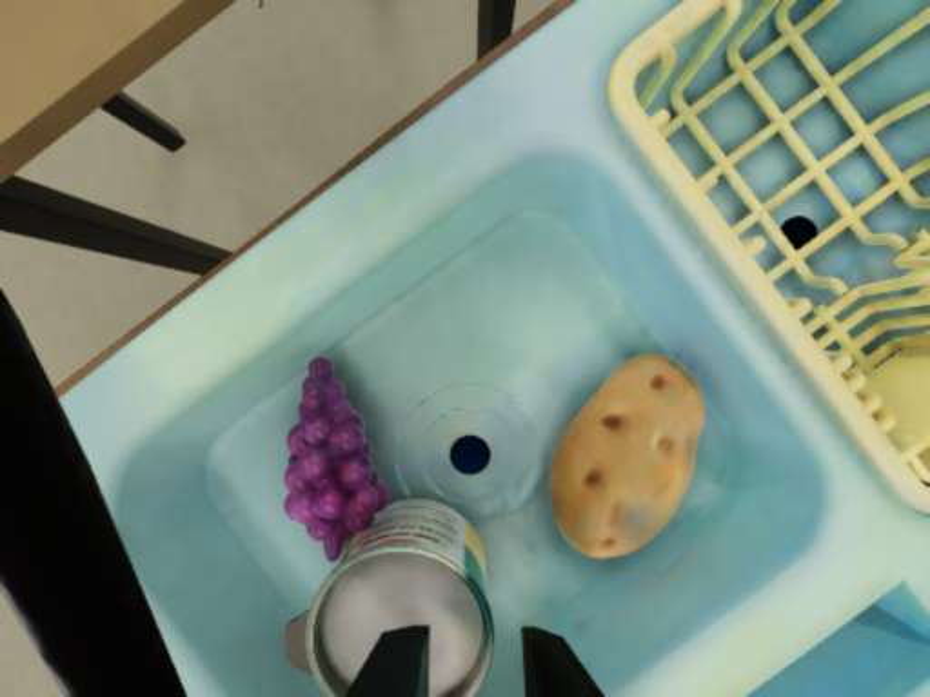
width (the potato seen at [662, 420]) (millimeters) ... 51
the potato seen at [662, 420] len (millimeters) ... 82
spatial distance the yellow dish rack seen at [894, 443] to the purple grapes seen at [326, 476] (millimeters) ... 192
